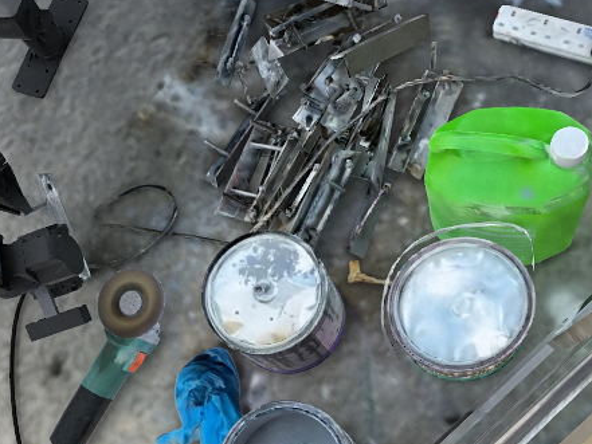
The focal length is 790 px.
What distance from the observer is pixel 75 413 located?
3.714 feet

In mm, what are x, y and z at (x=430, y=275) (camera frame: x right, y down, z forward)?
(165, 67, 968)

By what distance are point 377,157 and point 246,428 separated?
45.0 centimetres

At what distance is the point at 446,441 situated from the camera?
3.214ft

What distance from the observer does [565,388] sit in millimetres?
510

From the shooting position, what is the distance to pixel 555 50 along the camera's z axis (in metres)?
1.205

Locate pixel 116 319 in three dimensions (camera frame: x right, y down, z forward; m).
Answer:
(-0.261, 0.143, 1.134)

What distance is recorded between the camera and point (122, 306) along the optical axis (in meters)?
1.139

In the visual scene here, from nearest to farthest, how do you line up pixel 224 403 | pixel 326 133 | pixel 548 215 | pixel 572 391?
1. pixel 572 391
2. pixel 548 215
3. pixel 224 403
4. pixel 326 133

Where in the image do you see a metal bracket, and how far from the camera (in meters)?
(294,133), 1.210 meters

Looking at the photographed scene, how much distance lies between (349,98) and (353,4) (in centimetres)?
14.5

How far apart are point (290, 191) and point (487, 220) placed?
1.093ft

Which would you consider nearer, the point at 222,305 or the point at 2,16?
the point at 222,305

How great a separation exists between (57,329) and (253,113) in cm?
45.9

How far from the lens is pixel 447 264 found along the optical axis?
968 mm

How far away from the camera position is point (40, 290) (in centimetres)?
111.2

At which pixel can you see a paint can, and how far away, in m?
(481, 366), 0.911 m

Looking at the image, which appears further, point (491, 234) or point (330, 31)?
point (330, 31)

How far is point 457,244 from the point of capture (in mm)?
969
